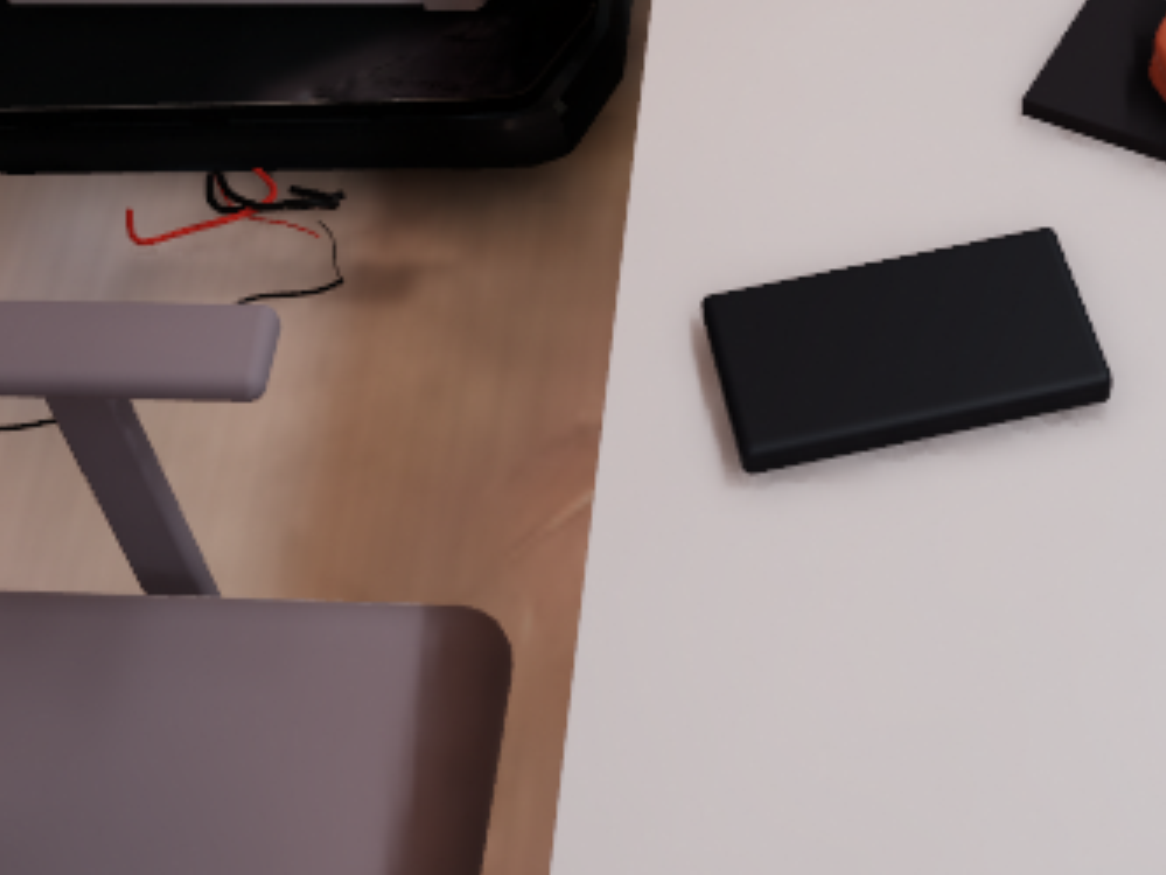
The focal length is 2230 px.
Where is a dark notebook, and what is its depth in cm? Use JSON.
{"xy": [1115, 54], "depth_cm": 138.2}
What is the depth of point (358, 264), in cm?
235.5
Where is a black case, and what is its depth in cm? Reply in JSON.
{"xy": [947, 327], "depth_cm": 125.4}
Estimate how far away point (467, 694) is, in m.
1.467
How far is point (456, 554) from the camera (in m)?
2.129
